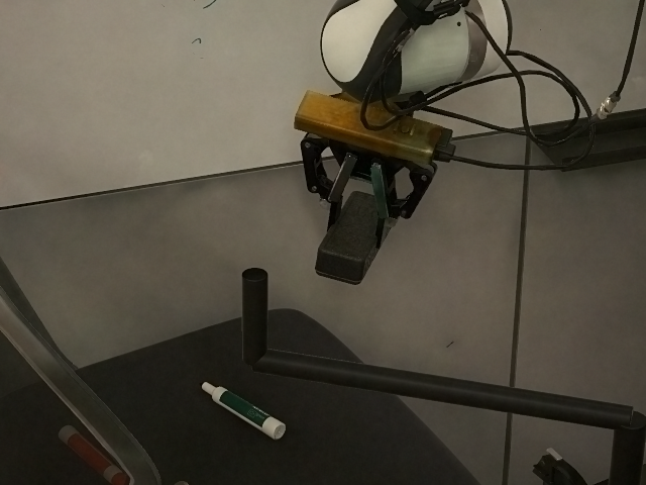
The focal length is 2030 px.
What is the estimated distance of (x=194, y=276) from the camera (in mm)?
2277

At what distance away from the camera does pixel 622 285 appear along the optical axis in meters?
2.49

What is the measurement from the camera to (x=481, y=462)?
100.79 inches

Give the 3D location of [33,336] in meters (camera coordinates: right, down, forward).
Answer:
(-0.221, 0.072, 1.551)

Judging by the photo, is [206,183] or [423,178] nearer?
[423,178]

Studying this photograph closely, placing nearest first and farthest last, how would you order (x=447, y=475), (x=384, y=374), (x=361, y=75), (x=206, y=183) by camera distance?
(x=384, y=374), (x=361, y=75), (x=447, y=475), (x=206, y=183)

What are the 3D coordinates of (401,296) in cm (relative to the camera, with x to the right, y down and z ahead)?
(9.2, 6.4, 238.7)

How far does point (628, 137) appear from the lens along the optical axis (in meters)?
2.35

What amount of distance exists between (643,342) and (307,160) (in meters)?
0.69

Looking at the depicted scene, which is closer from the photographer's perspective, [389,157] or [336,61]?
[336,61]

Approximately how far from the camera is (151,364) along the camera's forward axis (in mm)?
2148

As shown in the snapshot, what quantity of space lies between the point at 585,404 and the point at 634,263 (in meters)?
1.14

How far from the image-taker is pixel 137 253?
2237 mm

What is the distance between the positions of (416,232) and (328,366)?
957 mm

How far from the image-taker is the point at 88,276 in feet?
7.32

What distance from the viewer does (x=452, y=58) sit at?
1.82 m

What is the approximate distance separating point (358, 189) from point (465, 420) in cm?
38.5
